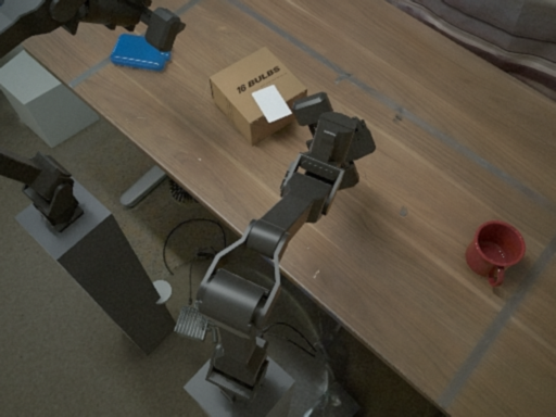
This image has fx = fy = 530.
Tell me whether the blue plastic ice pack at pixel (138, 50) is closer to the camera than the red cup at pixel (495, 239).

No.

What's the straight distance from pixel (27, 273) over to the cardboard box at pixel (234, 101)?

About 1256 millimetres.

Of pixel (160, 25) and the cardboard box at pixel (234, 101), which sits deeper in the scene?

The cardboard box at pixel (234, 101).

What's the depth of the white card at pixel (273, 103) in this frame?

About 1113 millimetres.

